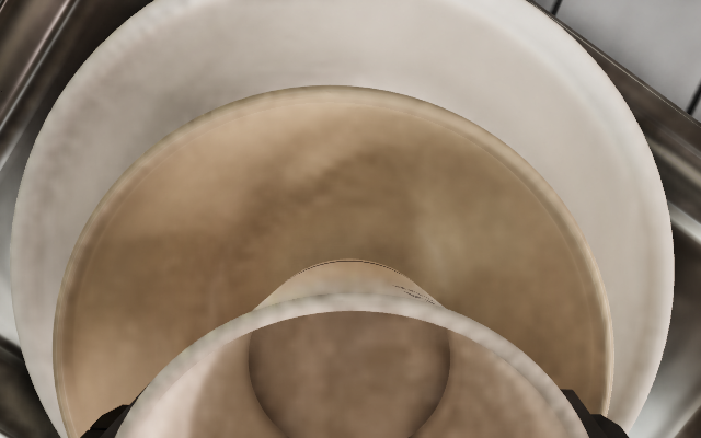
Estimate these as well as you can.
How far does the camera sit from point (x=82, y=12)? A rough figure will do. roughly 8 inches
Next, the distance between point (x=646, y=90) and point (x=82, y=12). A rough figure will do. roughly 6 inches
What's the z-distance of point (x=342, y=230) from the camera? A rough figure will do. roughly 8 inches
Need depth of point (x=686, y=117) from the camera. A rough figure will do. roughly 7 inches
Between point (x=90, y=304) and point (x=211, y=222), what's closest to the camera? point (x=90, y=304)
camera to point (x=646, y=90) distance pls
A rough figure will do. roughly 7 inches
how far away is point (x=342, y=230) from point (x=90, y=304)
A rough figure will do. roughly 3 inches
